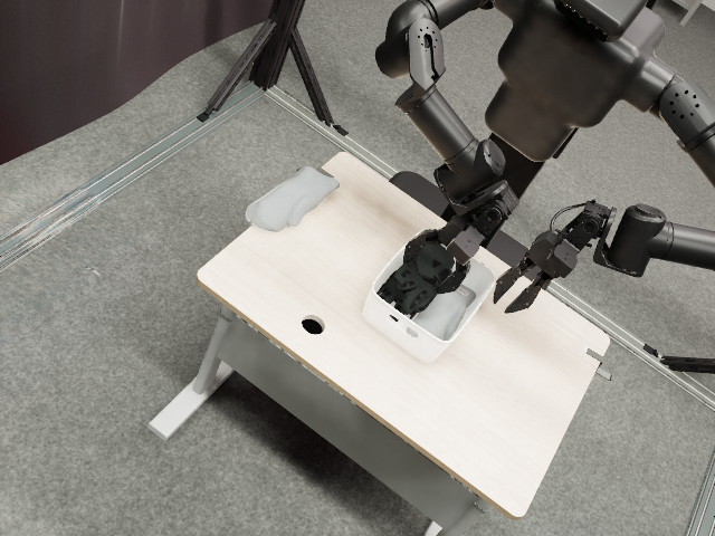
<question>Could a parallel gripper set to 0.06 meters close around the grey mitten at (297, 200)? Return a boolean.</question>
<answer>false</answer>
